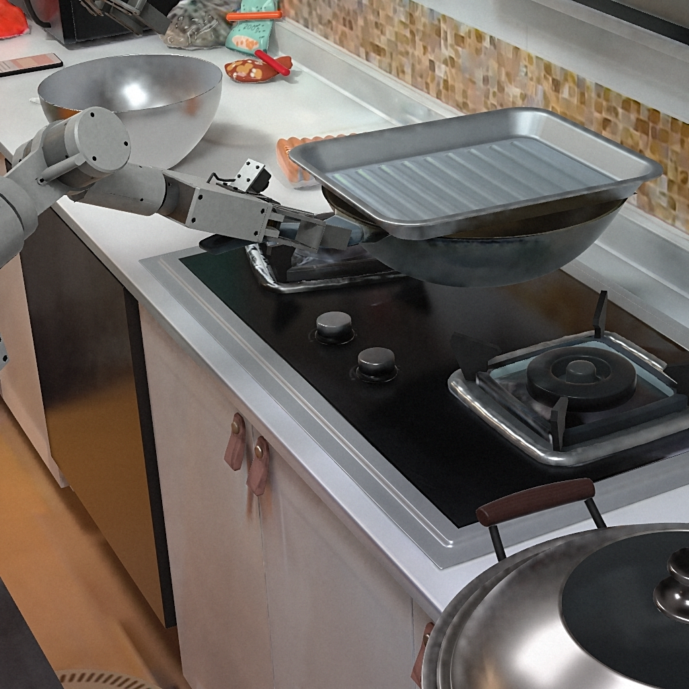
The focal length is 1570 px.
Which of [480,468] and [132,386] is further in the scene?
[132,386]

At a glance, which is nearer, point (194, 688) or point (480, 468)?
point (480, 468)

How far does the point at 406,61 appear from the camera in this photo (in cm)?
250.6

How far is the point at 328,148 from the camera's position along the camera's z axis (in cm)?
182.2

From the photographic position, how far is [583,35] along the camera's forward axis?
6.699 feet

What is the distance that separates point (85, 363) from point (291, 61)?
28.17 inches

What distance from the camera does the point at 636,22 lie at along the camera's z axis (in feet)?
5.915

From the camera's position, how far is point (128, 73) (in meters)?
2.528

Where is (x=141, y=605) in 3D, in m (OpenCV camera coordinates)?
(-0.357, 0.459, 2.759)

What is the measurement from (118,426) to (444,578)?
0.985 m

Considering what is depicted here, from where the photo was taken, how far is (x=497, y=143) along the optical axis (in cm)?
189.3

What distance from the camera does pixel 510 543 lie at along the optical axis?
148.8 cm

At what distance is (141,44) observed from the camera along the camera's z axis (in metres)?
3.014

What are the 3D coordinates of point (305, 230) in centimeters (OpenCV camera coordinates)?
(-4.0, -11.6, 159.3)

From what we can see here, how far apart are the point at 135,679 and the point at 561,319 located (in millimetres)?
1085

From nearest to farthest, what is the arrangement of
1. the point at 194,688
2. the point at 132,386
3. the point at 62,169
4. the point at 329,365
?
the point at 62,169 < the point at 329,365 < the point at 132,386 < the point at 194,688

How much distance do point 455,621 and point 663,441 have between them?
1.614 ft
